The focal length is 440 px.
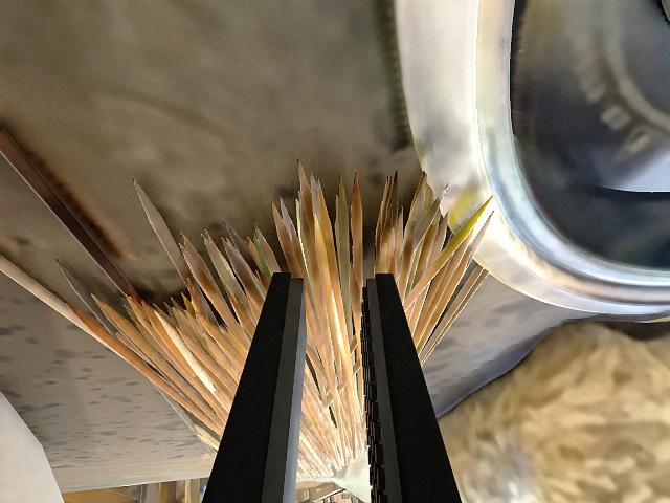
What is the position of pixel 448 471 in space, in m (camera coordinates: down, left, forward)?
(0.033, -0.017, 0.065)

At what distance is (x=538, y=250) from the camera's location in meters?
0.15

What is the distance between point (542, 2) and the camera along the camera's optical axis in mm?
129

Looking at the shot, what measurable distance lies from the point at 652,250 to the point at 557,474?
110 millimetres

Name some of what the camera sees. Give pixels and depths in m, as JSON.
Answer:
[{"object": "skewer", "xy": [304, 183], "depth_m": 0.088}]

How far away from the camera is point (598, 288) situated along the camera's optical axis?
0.18 m

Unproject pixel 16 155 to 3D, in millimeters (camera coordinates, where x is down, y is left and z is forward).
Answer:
(-17, 57, 78)

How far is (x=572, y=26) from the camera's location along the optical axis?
0.450 ft

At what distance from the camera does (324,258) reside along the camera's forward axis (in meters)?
0.11

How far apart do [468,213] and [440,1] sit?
5.8 centimetres

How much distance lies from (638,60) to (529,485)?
18.7 cm

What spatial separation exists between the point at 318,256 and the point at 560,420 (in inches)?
6.24

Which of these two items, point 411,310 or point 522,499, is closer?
point 411,310

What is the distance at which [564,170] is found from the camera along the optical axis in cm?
19.7

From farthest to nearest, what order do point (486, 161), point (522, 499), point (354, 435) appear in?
point (354, 435)
point (522, 499)
point (486, 161)

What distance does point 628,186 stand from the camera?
0.706 feet

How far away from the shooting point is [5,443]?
5.20 inches

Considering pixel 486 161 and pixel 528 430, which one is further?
pixel 528 430
